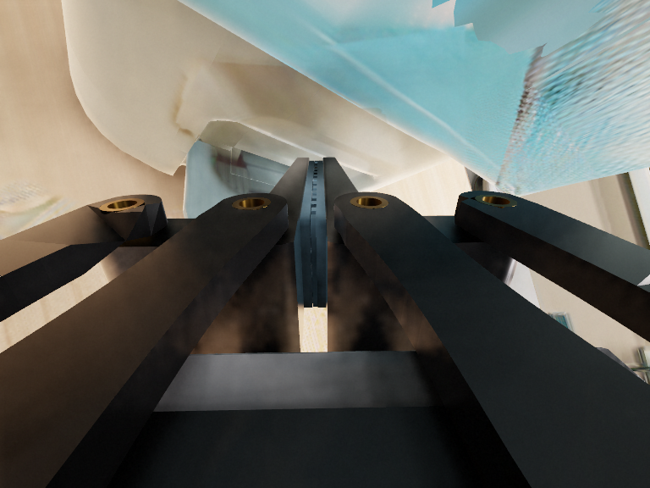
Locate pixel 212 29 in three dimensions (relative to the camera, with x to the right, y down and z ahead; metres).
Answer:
(-0.024, -0.047, 0.063)

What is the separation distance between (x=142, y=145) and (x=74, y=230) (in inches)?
3.70

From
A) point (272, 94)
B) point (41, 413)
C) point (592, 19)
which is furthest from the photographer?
point (272, 94)

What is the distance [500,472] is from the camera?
0.047 feet

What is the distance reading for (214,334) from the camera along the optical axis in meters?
0.051

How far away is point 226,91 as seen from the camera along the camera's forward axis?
3.09 inches

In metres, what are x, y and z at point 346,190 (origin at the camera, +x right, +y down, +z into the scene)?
(0.005, -0.013, 0.071)

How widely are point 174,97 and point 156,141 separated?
3.1 centimetres

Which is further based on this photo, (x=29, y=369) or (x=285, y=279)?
(x=285, y=279)

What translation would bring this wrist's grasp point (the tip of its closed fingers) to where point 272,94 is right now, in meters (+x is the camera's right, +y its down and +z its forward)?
(-0.011, -0.019, -0.035)

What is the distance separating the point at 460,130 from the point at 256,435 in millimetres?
66

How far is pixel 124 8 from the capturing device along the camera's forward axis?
0.216ft

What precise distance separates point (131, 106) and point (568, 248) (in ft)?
0.388

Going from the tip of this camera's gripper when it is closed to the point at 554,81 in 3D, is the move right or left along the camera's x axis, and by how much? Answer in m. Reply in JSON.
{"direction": "right", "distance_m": 0.043}

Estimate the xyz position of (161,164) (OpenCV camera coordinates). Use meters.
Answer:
(-0.070, -0.034, 0.124)

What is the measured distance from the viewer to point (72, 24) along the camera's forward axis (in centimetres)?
8.5

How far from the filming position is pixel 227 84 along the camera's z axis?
0.249ft

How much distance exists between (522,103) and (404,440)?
63 millimetres

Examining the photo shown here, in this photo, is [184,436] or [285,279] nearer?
[184,436]

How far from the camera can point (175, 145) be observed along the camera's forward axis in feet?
0.353

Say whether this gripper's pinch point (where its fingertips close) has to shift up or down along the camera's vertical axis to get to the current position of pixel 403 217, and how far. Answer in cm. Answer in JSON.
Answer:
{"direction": "down", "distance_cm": 1.7}

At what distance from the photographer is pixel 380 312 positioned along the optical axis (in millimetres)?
49

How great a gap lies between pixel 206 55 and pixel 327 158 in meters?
0.050

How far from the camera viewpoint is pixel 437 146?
66 millimetres

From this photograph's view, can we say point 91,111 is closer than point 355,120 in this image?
No

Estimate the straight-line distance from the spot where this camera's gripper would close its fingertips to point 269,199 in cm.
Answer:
6.7

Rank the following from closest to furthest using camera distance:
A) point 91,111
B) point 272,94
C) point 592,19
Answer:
point 592,19
point 272,94
point 91,111
